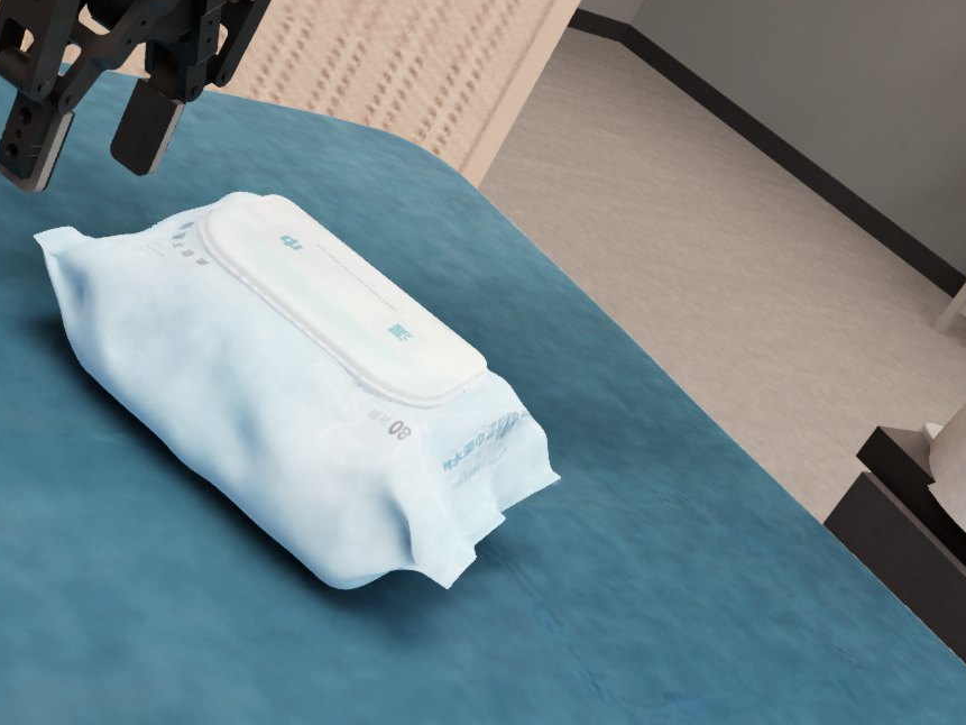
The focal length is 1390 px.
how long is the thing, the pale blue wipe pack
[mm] 170 mm.
